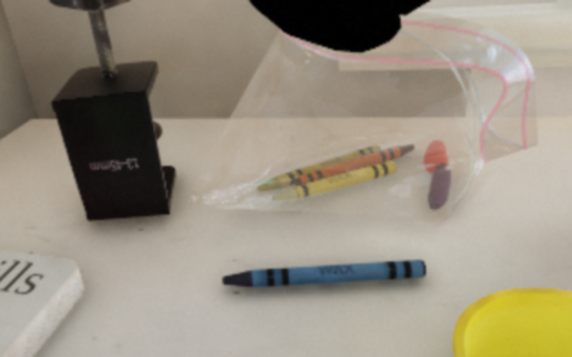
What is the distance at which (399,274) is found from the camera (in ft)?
0.687

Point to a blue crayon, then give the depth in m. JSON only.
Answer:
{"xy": [399, 273], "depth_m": 0.209}

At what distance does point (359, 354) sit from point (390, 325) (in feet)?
0.065

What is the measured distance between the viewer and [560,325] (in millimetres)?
158

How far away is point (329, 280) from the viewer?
0.682 feet

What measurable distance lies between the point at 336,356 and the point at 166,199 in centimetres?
12.9

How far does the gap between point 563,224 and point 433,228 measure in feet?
0.191

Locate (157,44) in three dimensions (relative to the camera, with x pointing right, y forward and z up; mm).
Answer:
(-101, 383, 105)

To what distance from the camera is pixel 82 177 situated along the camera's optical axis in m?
0.245

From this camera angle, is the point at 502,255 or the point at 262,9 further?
the point at 502,255

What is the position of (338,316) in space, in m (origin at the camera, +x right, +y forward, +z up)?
(0.020, 0.194, -0.055)

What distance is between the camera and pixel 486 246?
0.234 metres

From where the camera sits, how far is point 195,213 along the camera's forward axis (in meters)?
0.266

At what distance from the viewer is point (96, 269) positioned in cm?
22.3

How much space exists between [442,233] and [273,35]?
201 mm

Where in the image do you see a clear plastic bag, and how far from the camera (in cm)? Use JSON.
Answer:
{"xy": [325, 118], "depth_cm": 23.9}

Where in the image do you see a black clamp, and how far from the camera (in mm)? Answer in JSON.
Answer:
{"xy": [101, 105], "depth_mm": 227}

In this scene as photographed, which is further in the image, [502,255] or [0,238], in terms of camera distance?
[0,238]

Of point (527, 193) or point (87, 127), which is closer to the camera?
point (87, 127)

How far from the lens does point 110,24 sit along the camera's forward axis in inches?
14.95
